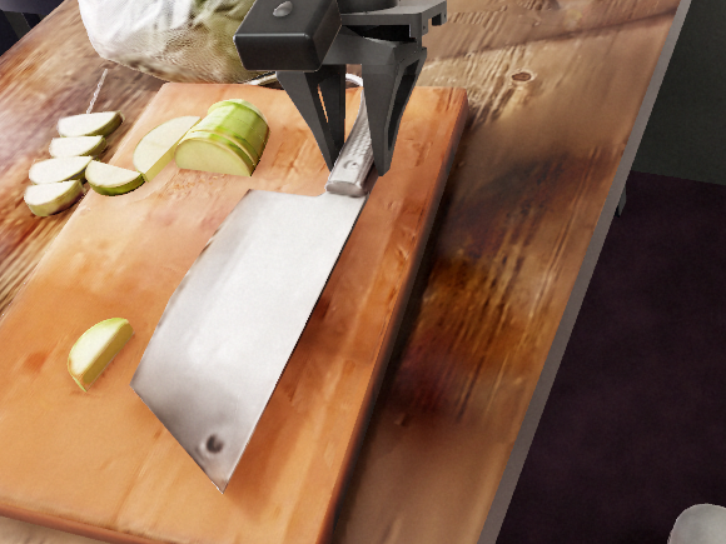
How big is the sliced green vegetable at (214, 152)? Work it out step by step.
True span: about 5.5 cm
Edge pixels: (175, 147), (249, 157)
Span in the image = sqrt((249 - 175)^2 + (157 - 147)^2) = 75 px
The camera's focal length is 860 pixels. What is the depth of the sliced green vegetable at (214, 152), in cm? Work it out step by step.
Distance = focal length * true span / span in the image = 860 * 5.5 / 75 = 63.1 cm
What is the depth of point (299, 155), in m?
0.601
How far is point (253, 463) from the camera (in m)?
0.431
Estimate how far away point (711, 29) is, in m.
1.275
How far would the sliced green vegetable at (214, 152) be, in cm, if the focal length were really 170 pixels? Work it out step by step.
Distance = focal length * true span / span in the image = 170 * 5.5 / 75 = 12.5 cm
